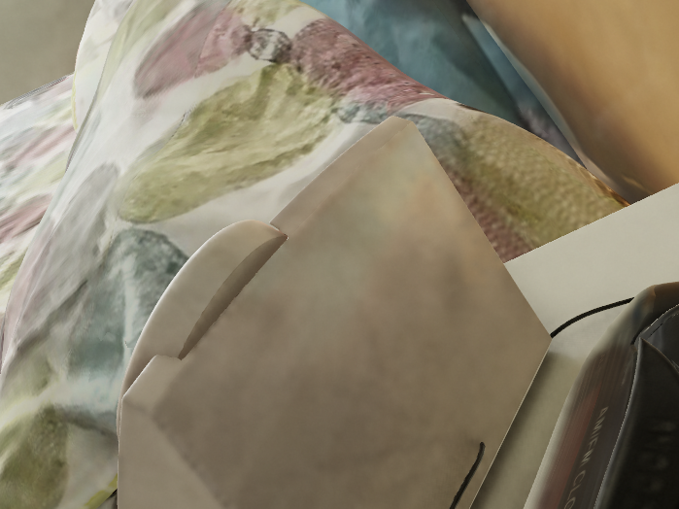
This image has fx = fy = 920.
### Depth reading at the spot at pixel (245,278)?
Maybe 18.0 cm.

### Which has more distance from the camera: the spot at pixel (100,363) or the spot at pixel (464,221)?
It would be the spot at pixel (100,363).

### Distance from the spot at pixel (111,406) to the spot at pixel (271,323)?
It comes to 33.9 cm.

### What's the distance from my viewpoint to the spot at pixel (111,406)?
Maybe 49.3 cm.

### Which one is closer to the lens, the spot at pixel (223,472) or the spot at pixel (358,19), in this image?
Looks like the spot at pixel (223,472).

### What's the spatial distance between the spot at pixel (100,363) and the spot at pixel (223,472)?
About 35.5 cm.

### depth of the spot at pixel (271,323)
The camera is 17.8 cm from the spot at pixel (271,323).

